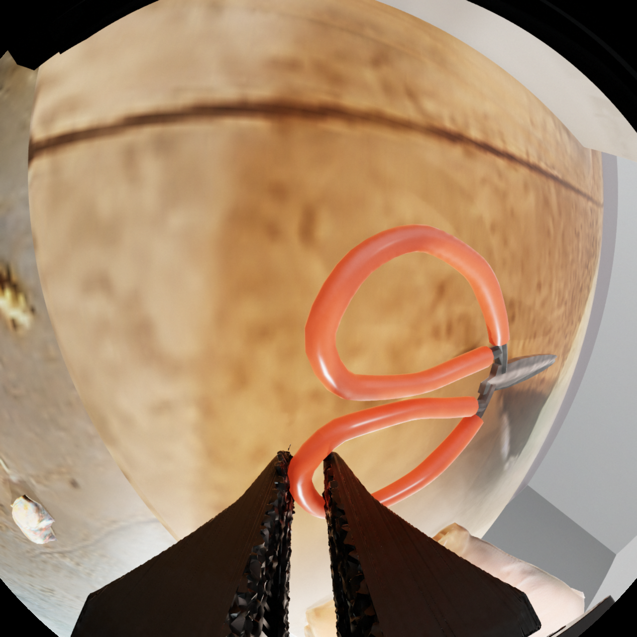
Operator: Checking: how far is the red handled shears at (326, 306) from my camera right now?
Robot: About 6.4 centimeters.
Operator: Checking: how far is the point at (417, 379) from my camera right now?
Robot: About 8.5 centimeters.
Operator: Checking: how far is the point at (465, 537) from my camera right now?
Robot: About 22.7 centimeters.
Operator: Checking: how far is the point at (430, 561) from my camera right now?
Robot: About 2.9 centimeters.
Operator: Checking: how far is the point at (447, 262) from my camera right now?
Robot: About 8.2 centimeters.
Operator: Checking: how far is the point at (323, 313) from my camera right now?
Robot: About 6.4 centimeters.
